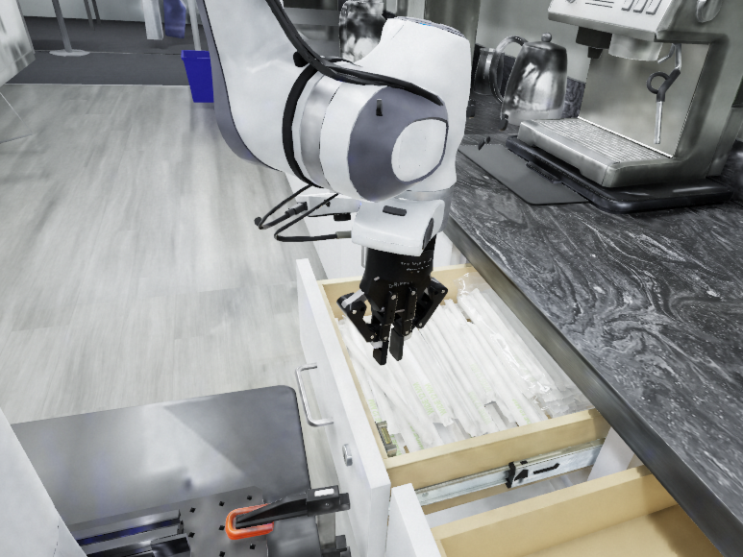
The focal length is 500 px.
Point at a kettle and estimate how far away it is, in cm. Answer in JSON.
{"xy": [546, 84], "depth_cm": 123.7}
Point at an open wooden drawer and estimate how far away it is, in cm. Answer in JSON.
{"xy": [370, 449], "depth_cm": 46.8}
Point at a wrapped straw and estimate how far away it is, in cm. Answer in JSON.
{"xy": [398, 402], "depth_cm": 60.9}
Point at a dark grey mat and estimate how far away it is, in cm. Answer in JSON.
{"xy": [522, 186], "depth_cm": 92.7}
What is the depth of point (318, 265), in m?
2.313
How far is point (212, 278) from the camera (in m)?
2.155
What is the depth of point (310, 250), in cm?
242.6
